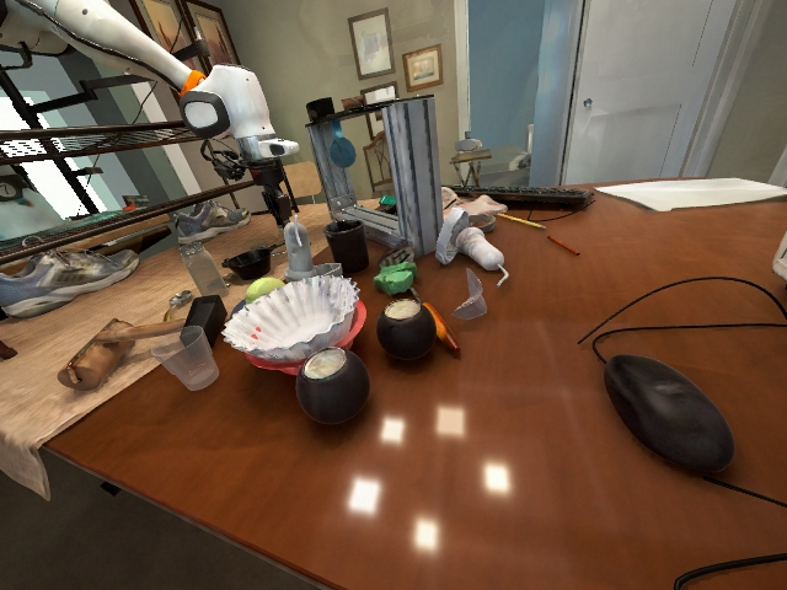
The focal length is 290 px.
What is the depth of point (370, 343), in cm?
36.8
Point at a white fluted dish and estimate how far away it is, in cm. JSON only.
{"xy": [295, 333], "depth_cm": 37.9}
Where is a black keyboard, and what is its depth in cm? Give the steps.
Pixel: (579, 196)
Opposite edges: (457, 195), (587, 199)
Apparent size = sqrt((587 - 457)^2 + (199 - 195)^2) = 130 px
Physical size: about 30.8 cm
Distance = focal length * physical size / apparent size = 290 * 30.8 / 130 = 68.7 cm
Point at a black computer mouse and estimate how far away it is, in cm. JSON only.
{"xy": [675, 427], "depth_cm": 19.5}
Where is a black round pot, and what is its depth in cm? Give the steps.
Pixel: (422, 332)
Opposite edges: (377, 337), (436, 327)
Apparent size = sqrt((436 - 377)^2 + (337 - 327)^2) = 60 px
Physical size: about 6.6 cm
Distance = focal length * physical size / apparent size = 290 * 6.6 / 60 = 31.9 cm
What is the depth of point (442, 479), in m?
0.218
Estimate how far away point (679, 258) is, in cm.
42.5
